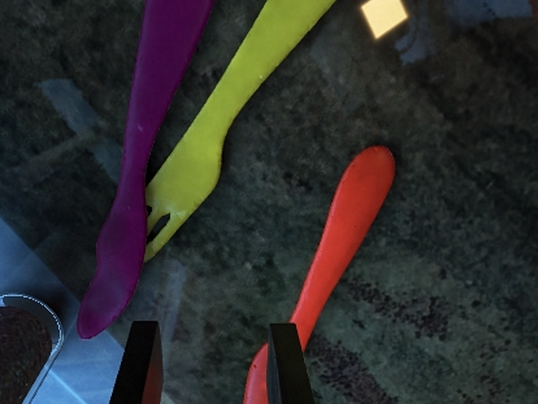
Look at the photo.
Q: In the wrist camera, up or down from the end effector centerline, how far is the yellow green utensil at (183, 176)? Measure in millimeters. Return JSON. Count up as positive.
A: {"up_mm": 23}
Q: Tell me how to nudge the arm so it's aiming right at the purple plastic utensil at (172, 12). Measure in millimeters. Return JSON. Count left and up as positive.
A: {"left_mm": 17, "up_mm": 80}
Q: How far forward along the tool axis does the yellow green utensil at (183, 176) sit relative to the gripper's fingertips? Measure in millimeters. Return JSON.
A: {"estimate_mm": 80}
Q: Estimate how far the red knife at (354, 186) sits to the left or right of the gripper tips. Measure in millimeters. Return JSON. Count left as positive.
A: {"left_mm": -55}
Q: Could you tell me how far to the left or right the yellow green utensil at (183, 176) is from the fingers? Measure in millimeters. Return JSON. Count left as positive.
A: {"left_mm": 15}
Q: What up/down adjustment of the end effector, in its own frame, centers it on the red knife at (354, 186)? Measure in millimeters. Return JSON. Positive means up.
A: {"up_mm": 18}
